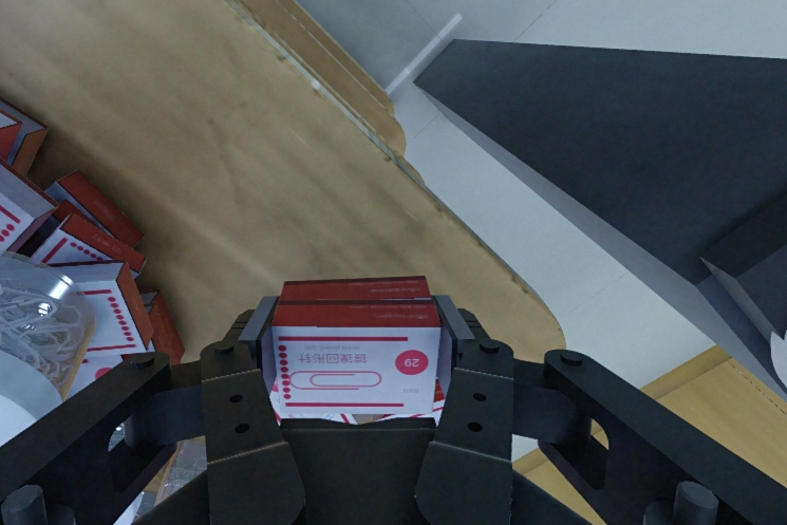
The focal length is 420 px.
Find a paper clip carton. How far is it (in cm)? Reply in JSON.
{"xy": [422, 292], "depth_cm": 14.4}
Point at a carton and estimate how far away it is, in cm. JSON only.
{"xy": [104, 285], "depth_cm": 13.9}
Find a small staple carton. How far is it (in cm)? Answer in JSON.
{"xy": [74, 244], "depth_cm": 14.3}
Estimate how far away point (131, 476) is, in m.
0.09
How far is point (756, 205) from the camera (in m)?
0.21
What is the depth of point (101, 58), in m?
0.16
